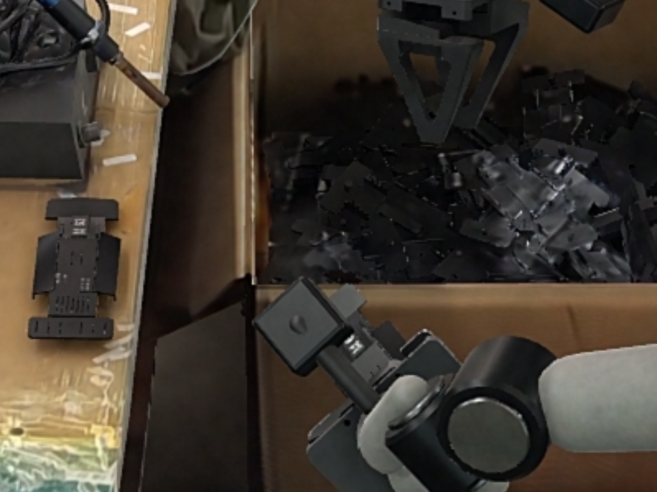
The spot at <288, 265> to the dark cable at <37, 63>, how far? 0.68 metres
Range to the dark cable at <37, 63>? 2.98 metres
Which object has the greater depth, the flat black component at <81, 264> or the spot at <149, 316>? the spot at <149, 316>
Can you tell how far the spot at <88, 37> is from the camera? 2.99 metres
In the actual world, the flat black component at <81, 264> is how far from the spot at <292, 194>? 0.95 metres
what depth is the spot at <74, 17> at 2.99 metres
